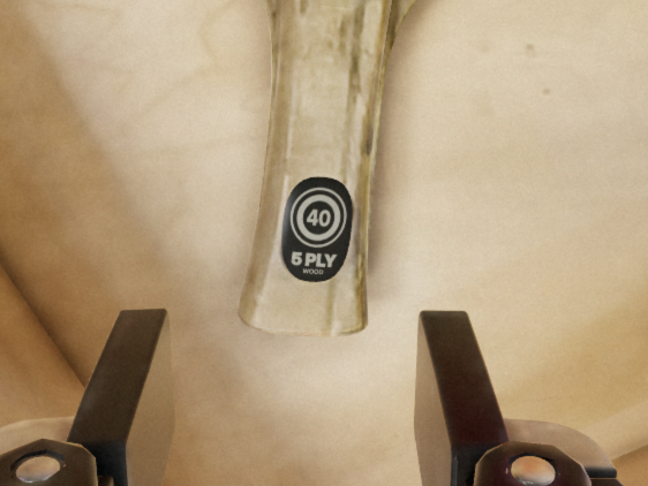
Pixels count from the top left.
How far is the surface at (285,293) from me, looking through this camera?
23.2 cm
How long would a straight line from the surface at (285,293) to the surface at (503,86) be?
7.5 cm
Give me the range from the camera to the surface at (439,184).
25.1 cm
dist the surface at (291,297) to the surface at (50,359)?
6.9 cm
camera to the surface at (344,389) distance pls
27.2 cm
